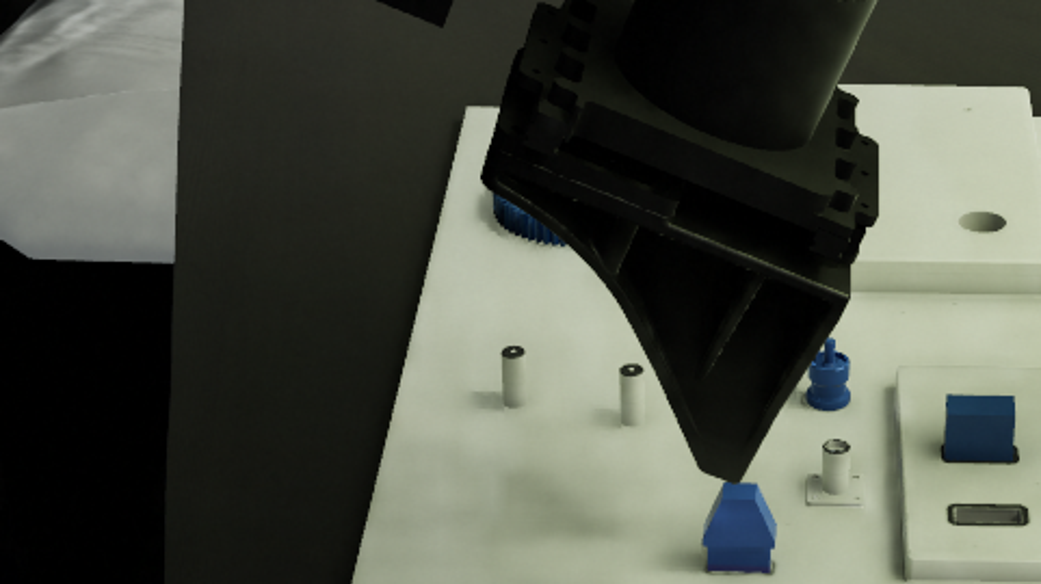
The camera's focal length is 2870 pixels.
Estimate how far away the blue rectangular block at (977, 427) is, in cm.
87.7
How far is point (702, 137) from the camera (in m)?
0.73
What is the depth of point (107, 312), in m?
1.95
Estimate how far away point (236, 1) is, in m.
1.22
